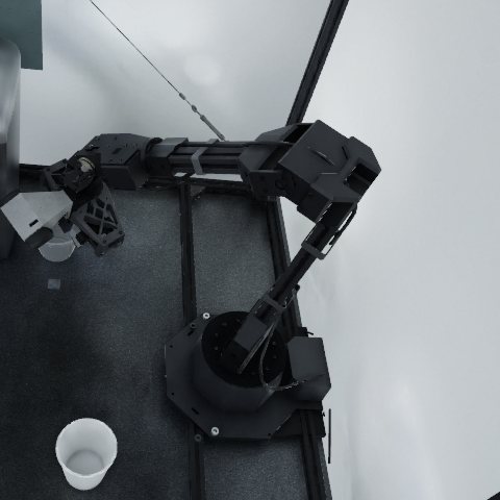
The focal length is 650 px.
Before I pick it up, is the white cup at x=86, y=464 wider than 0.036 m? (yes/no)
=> yes
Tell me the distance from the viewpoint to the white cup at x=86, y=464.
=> ~0.876 m
